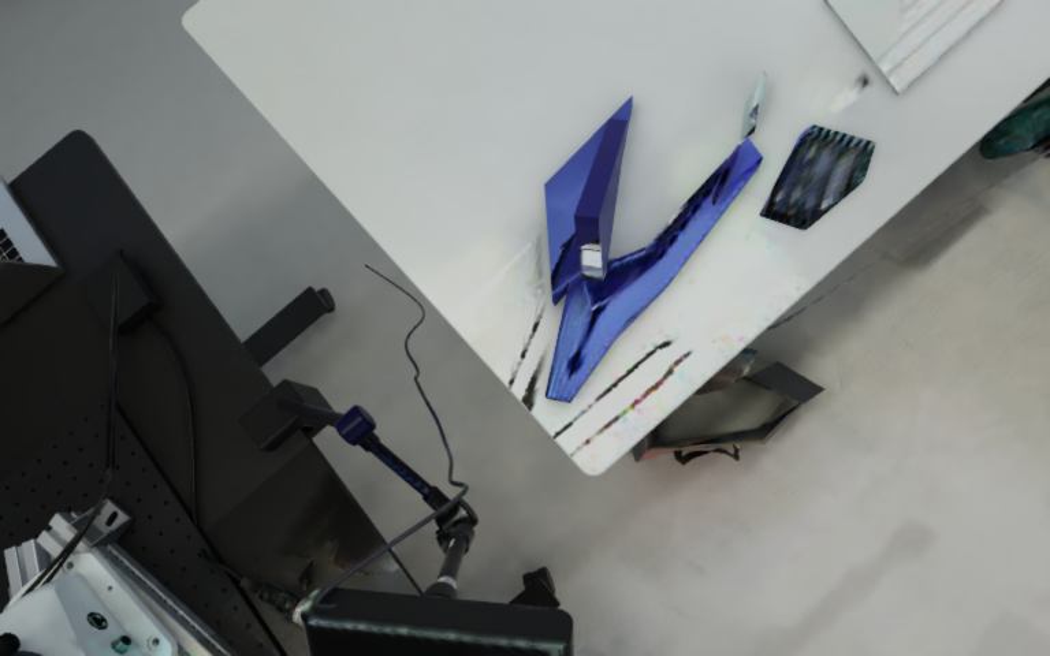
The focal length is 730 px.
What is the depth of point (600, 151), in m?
0.706
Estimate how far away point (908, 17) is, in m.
0.778
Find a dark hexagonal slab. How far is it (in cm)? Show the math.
Position in the image: (807, 190)
Edge pixels: (796, 228), (844, 132)
Size in pixels = √((844 - 796)² + (228 - 132)²) = 107 px
Actual size ≈ 11.5 cm
Distance from the camera = focal length · actual size / size in pixels = 730 · 11.5 / 107 = 78.5 cm
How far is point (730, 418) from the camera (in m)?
1.283
